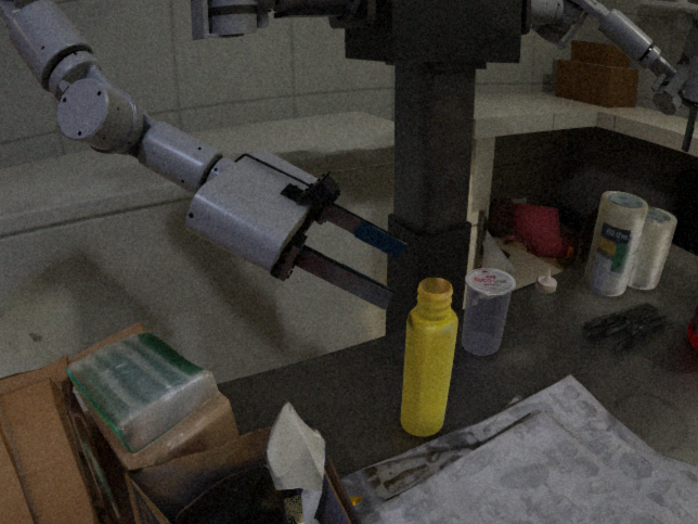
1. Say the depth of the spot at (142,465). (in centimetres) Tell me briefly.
37.4 centimetres from the camera.
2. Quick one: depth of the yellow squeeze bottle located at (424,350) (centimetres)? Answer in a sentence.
I'd estimate 46.5 centimetres.
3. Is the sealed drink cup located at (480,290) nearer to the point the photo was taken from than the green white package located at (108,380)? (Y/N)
N
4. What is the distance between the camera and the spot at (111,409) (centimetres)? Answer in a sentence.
That's 38.6 centimetres.
